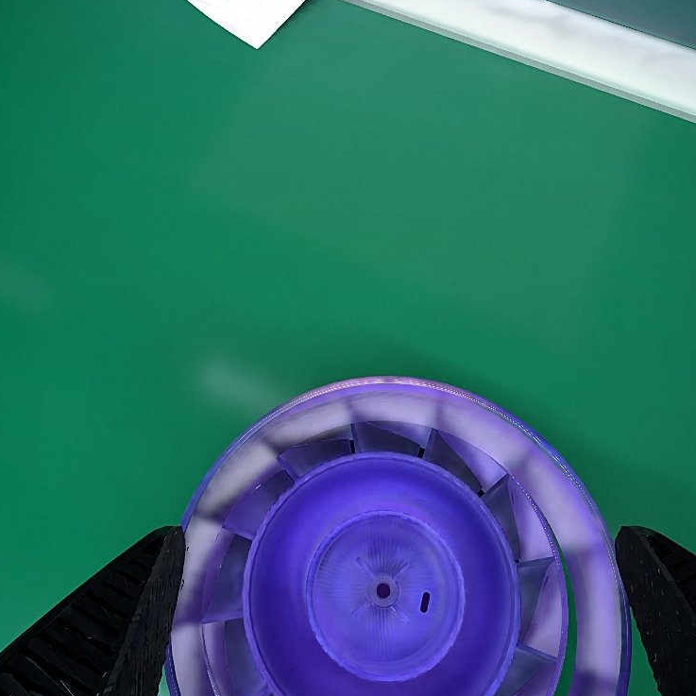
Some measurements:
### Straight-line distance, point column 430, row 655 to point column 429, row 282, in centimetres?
Roughly 17.2 centimetres.

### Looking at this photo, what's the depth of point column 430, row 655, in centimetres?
Looks like 17.7 centimetres.

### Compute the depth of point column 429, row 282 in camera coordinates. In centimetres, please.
29.2 centimetres or so.

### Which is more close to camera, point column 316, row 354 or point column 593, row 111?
Closer: point column 316, row 354

